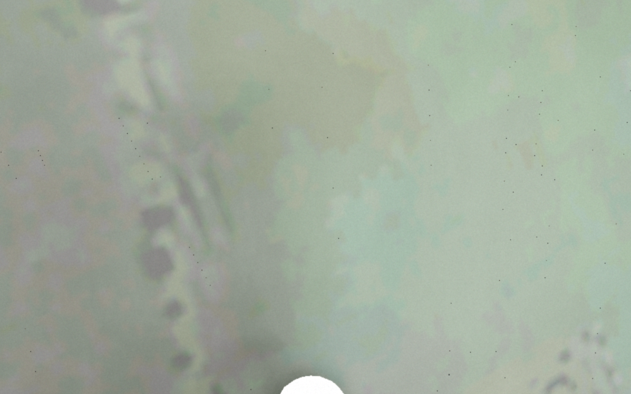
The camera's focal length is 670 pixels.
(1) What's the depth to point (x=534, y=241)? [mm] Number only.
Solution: 208
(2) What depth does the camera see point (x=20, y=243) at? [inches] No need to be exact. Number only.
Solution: 6
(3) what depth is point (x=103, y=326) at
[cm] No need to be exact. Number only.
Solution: 17
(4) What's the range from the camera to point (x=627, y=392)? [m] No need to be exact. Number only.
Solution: 0.22
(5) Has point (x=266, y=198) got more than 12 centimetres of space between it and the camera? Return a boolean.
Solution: true
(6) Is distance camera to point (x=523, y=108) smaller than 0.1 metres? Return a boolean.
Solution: false
